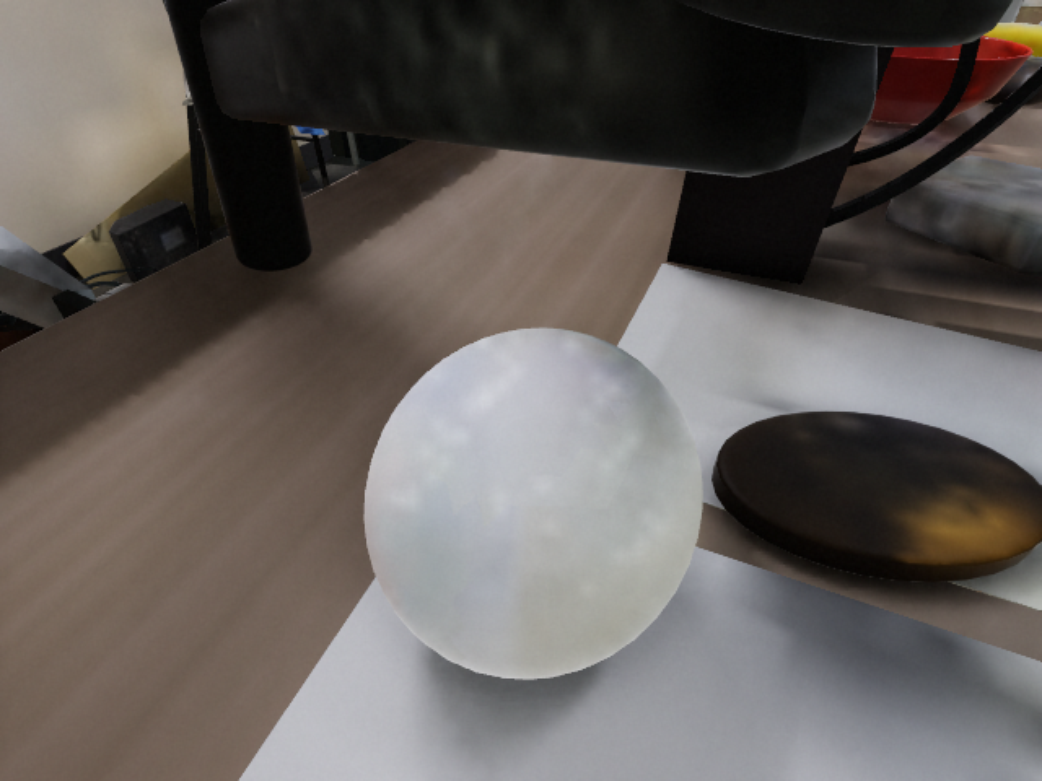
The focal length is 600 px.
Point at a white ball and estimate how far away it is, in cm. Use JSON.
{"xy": [595, 482], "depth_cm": 9.6}
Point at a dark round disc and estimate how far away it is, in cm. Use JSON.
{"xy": [919, 505], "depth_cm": 15.1}
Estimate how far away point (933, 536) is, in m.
0.144
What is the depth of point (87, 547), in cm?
15.6
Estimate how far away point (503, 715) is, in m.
0.121
